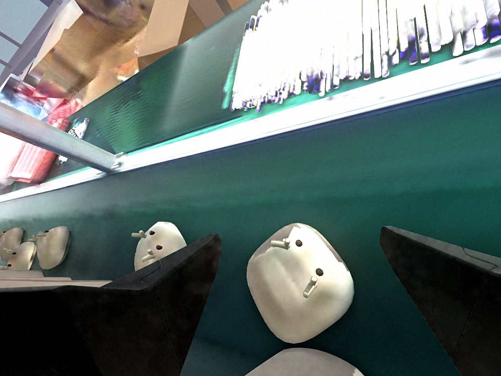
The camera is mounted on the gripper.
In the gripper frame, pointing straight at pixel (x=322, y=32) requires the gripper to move up.
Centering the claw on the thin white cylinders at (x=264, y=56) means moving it 1.1 inches to the left and 6.2 inches up.
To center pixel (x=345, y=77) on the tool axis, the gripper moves 2.8 inches to the right and 4.4 inches up.
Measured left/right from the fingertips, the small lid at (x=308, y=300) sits 0.6 inches to the right.
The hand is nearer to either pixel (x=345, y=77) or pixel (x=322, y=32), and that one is pixel (x=345, y=77).
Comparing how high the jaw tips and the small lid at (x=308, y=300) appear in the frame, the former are higher.
